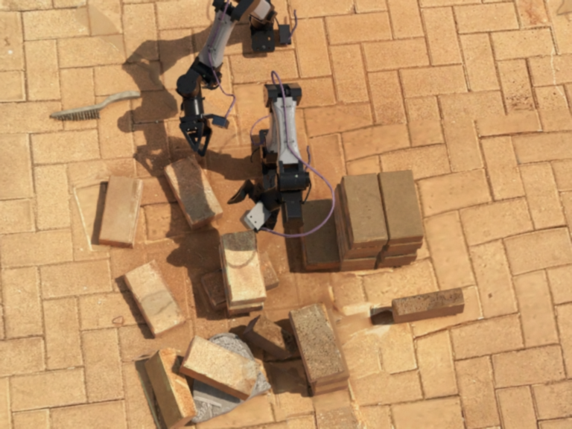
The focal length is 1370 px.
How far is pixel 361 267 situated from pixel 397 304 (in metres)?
0.17

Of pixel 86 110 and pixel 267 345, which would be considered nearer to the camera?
pixel 267 345

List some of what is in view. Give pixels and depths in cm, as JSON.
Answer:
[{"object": "brown brick", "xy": [313, 346], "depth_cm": 370.0}]

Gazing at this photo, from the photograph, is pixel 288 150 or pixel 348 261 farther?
pixel 348 261

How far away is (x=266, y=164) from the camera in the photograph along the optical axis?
13.109 ft

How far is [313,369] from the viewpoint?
368.3cm

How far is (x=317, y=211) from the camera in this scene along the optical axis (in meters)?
3.95

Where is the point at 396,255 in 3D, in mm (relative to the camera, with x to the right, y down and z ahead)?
(312, 117, 3869)

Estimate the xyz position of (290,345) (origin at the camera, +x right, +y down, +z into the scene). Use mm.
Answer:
(11, 360, 3755)

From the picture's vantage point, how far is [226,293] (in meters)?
3.81

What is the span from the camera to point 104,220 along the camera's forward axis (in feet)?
12.77

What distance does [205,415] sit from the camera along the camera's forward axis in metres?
3.71

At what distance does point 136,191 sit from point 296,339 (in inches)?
25.11

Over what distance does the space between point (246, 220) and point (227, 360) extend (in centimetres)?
38.4

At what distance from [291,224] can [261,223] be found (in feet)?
0.30

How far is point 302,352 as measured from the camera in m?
3.70

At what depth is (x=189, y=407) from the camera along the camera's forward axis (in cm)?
366.7
